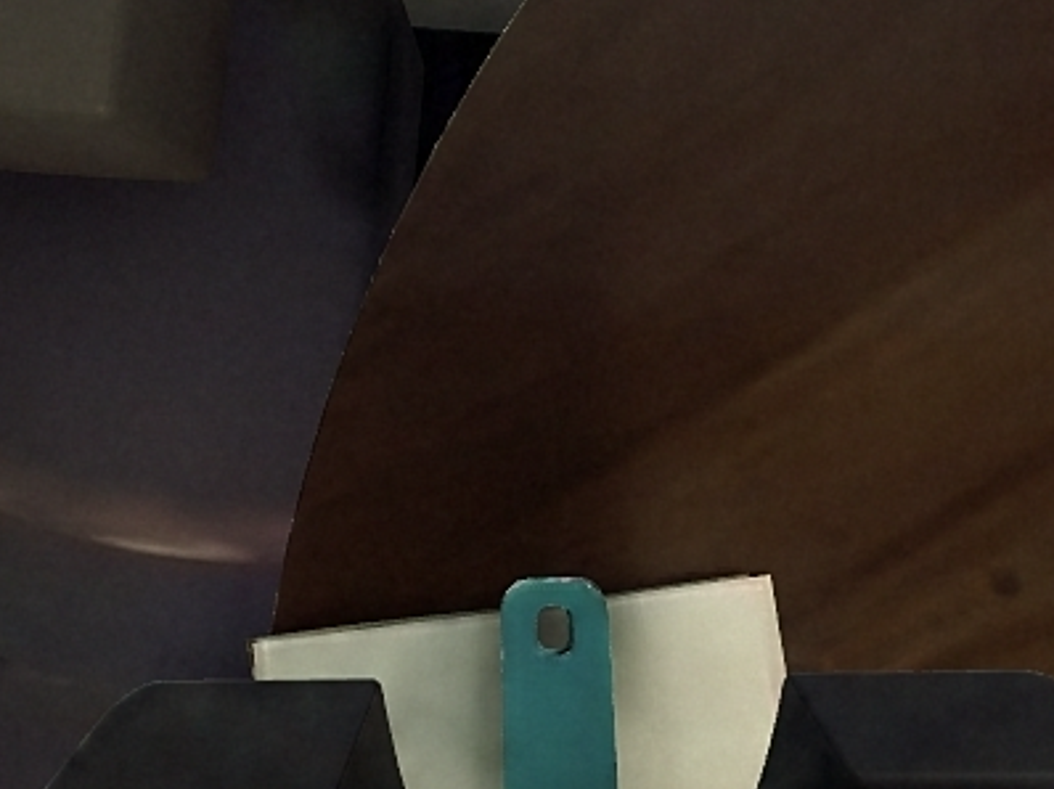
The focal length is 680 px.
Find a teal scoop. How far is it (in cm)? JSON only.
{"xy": [570, 716], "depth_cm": 13.1}
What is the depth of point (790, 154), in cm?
15.6
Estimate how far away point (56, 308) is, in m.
0.838
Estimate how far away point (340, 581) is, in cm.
16.3
